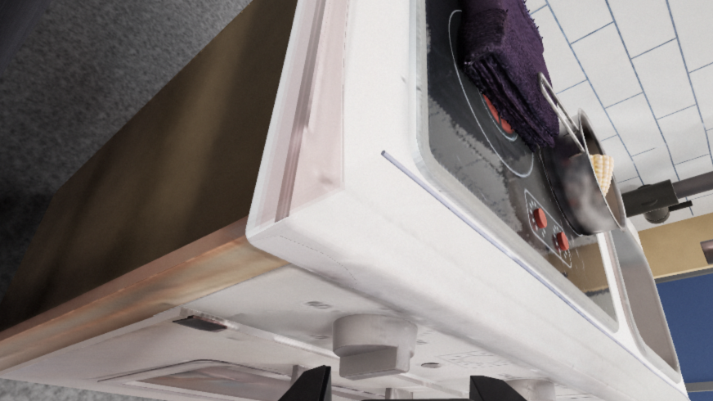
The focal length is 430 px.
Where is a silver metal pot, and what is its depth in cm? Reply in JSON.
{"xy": [578, 144], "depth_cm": 28.2}
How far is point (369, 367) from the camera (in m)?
0.199
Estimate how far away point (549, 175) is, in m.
0.310
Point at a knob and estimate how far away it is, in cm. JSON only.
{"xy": [360, 344], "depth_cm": 19.1}
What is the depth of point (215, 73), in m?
0.345
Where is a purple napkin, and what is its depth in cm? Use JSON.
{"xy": [492, 2], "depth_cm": 24.4}
